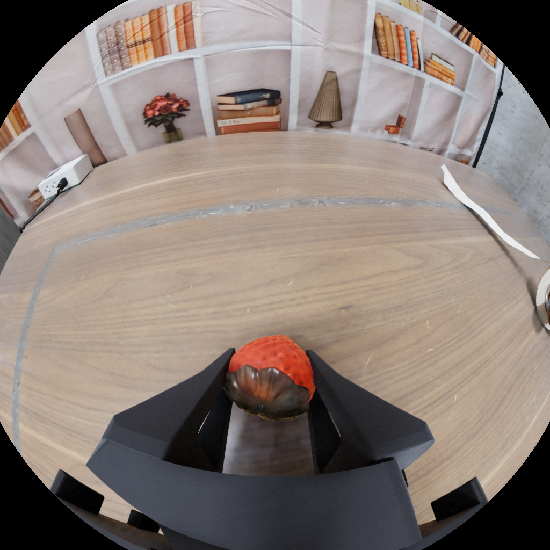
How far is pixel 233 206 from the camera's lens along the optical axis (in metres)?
0.23

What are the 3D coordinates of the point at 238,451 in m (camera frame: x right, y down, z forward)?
(-0.023, 0.112, 0.103)

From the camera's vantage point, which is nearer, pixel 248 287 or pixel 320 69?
pixel 248 287

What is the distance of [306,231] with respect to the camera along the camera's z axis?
0.21m

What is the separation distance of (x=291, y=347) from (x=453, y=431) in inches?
6.69

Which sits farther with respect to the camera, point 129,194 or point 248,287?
point 129,194

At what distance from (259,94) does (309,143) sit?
142mm

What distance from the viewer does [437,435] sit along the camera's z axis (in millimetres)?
100

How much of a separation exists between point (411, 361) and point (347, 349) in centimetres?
5.8

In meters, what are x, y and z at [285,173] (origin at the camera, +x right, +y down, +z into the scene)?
(0.015, -0.141, 0.276)

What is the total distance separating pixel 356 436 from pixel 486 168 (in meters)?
1.08

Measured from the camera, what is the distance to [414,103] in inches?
13.09

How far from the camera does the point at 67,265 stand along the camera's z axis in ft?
0.59

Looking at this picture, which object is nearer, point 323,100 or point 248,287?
point 248,287

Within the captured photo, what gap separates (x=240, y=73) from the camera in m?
0.26

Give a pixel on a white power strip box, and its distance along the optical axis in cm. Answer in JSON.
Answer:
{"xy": [53, 184], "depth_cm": 26.1}

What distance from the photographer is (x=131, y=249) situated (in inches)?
7.58

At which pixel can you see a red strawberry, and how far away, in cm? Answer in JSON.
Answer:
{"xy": [252, 380], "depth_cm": 7.7}

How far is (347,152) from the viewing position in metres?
0.34
